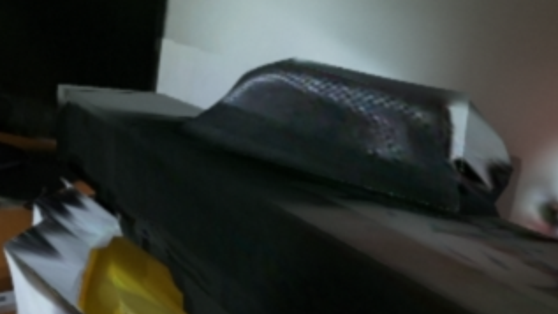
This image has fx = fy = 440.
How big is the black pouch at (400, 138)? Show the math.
Actual size ~ 13.7 cm
Edge pixels: (223, 97), (511, 164)
Size in the image = sqrt((511 - 223)**2 + (164 - 97)**2) = 296 px
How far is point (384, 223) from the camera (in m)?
0.159
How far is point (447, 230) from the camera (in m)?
0.163
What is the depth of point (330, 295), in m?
0.143
